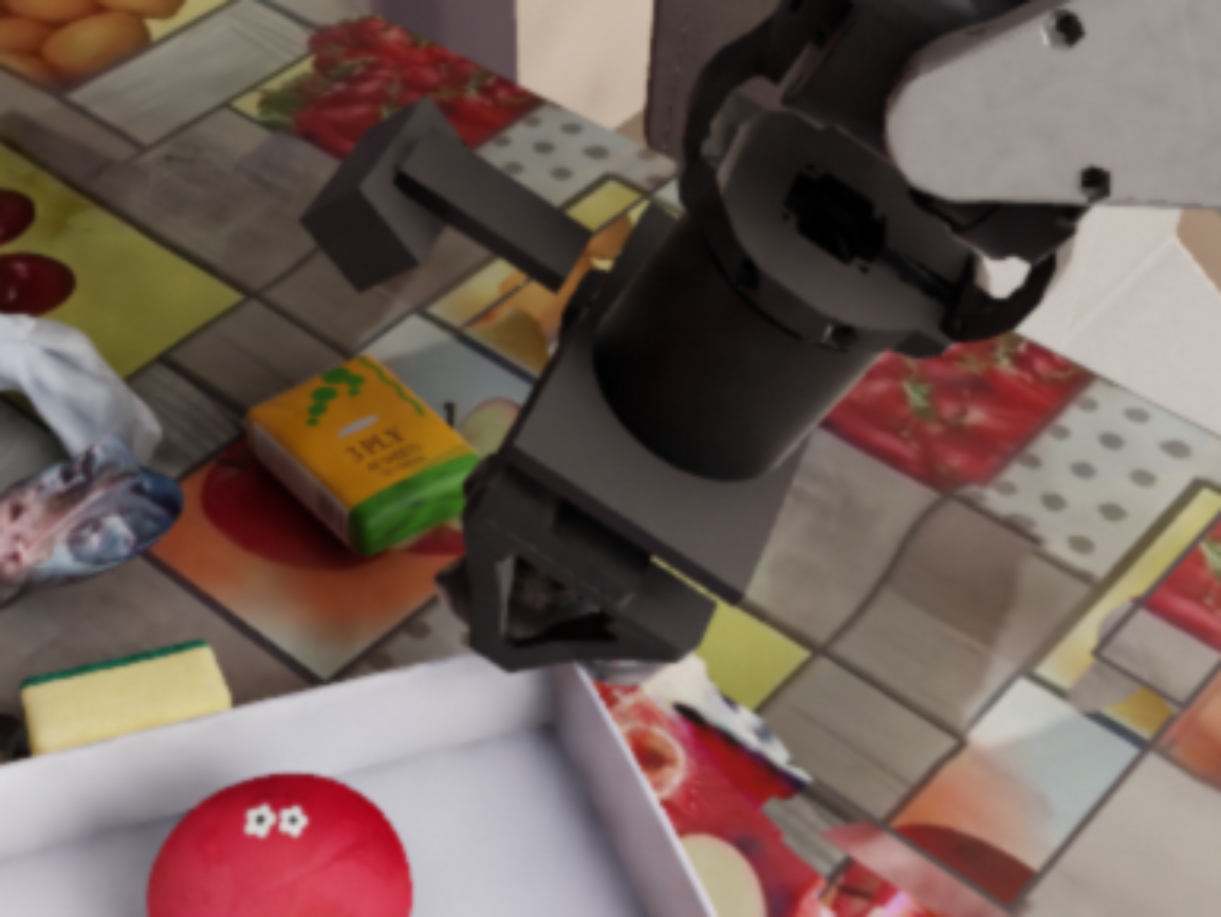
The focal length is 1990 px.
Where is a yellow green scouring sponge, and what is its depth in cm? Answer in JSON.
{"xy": [128, 680], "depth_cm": 59.6}
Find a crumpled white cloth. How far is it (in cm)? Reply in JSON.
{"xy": [80, 388], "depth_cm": 71.1}
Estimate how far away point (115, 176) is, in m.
0.843
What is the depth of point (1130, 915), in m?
0.584
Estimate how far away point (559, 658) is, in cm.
53.5
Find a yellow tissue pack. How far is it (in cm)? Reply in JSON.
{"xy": [401, 477], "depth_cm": 67.9}
